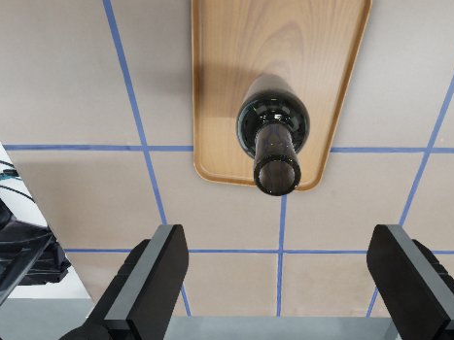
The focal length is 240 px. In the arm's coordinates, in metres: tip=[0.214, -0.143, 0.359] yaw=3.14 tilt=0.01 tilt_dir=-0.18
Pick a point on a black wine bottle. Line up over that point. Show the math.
Black wine bottle: pixel (270, 124)
Where the gripper would land: (268, 98)
Error right in the picture ~ -0.001 m
Error up in the picture ~ 0.011 m, after correcting for the viewing angle (in raw pixels, the point is below the landing spot)
Picture right, in the arm's axes = (cos(yaw), sin(yaw)) = (cos(3.14), sin(3.14)) = (-1.000, 0.002)
Picture up, in the arm's axes = (-sin(yaw), cos(yaw)) = (-0.002, -1.000)
Move = error right * picture right + error up * picture up = -0.001 * (-1.000, 0.002) + 0.011 * (-0.002, -1.000) = (0.001, -0.011) m
Target = tip + move = (0.214, -0.143) + (0.001, -0.011) = (0.215, -0.154) m
Distance to move = sqrt(0.001**2 + (-0.011)**2) = 0.011 m
Already lined up (within 0.02 m)? 0.011 < 0.02, so yes
